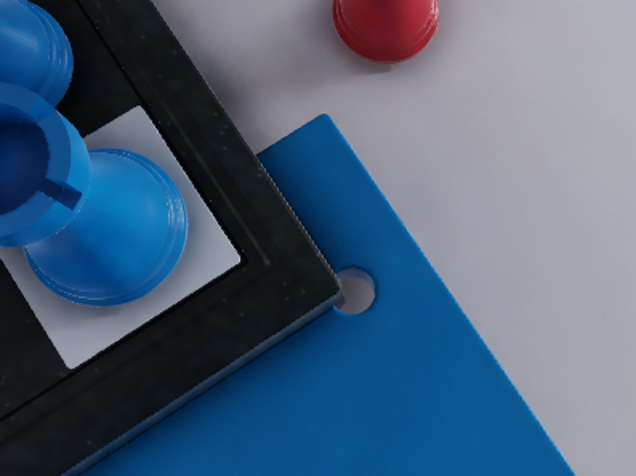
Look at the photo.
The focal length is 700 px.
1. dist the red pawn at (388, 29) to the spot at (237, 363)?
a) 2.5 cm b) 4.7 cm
b
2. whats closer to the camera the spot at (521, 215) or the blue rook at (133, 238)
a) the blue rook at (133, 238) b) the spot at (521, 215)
a
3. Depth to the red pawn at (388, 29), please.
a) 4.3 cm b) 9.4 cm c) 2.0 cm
b
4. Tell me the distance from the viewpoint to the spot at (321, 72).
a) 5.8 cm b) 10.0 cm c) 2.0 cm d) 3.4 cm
b
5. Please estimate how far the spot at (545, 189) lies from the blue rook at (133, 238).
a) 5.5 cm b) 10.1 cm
a
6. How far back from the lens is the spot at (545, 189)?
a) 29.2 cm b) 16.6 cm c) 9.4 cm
c
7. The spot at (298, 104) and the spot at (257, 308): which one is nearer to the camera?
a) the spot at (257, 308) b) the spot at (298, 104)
a
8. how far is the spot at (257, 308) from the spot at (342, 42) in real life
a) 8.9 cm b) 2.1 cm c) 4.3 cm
c
